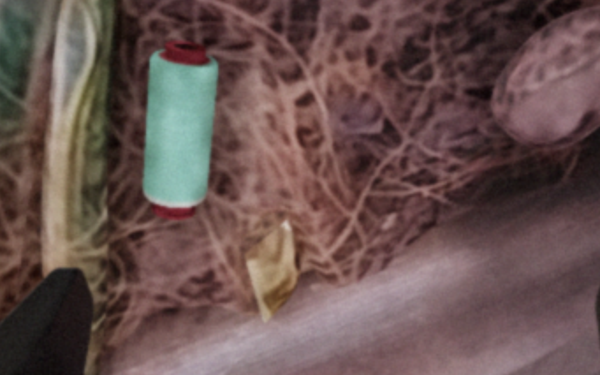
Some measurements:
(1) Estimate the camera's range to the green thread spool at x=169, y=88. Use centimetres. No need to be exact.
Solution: 22
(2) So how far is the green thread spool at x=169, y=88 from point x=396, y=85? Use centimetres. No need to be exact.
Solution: 7
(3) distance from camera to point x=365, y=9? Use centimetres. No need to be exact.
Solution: 21
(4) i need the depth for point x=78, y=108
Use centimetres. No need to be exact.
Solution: 24
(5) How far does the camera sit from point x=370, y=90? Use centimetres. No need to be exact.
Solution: 23
